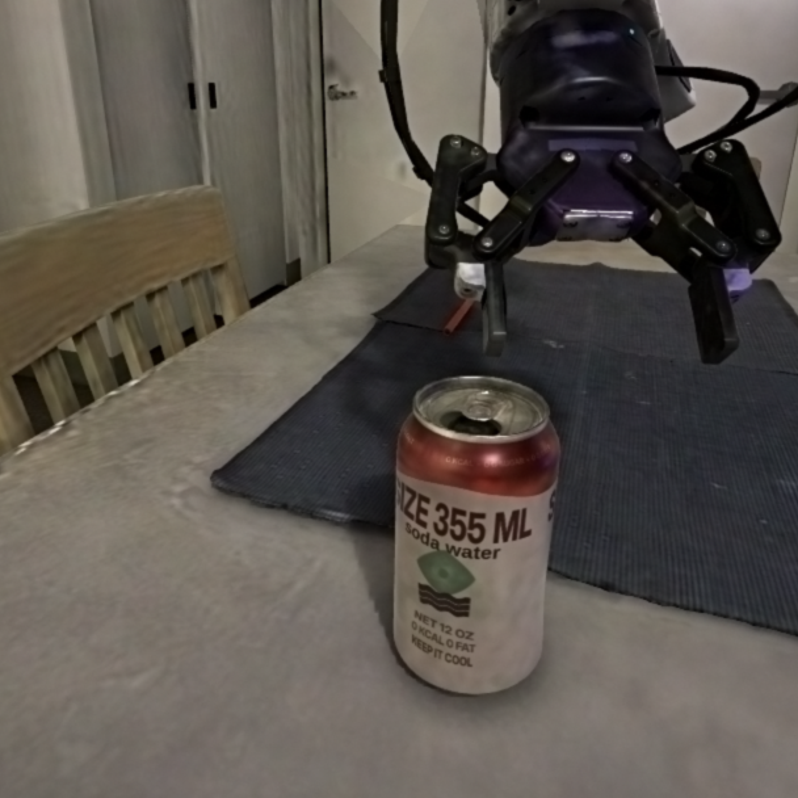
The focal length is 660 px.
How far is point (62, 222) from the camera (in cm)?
60.1
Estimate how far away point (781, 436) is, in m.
0.48
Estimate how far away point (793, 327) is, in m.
0.71
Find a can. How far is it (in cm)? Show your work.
Position in the image: (477, 529)
Edges: (472, 694), (480, 375)
Span in the image = √((480 - 472)² + (694 - 375)²) = 319 px
Actual span ≈ 12.8 cm
Depth = focal length · actual span / span in the image = 660 · 12.8 / 319 = 26.5 cm
